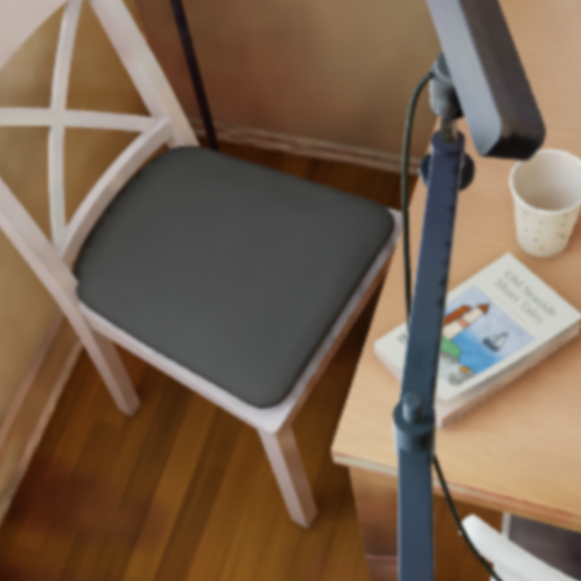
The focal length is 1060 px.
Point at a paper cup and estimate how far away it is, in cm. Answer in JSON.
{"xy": [557, 176], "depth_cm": 123.5}
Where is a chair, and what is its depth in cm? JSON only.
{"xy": [224, 235], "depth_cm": 165.4}
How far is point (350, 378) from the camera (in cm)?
204.5
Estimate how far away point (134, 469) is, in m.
2.014
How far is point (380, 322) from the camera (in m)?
1.251
